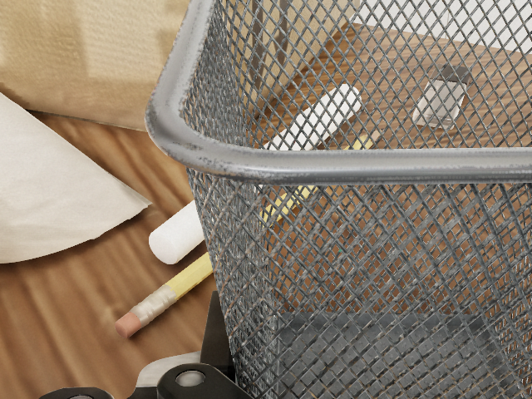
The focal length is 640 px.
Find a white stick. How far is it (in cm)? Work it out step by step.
Pixel: (190, 233)
Opposite edges: (168, 219), (192, 249)
Size in the image = √((192 - 168)² + (249 - 219)²) = 38 px
True size ≈ 1.4 cm
Distance = focal length × true size / size in the image = 640 × 1.4 / 38 = 23.6 cm
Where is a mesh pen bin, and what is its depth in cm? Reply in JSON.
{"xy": [385, 345], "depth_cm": 19.2}
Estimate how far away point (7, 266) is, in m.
0.24
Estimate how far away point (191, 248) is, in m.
0.24
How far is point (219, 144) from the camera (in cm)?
7.7
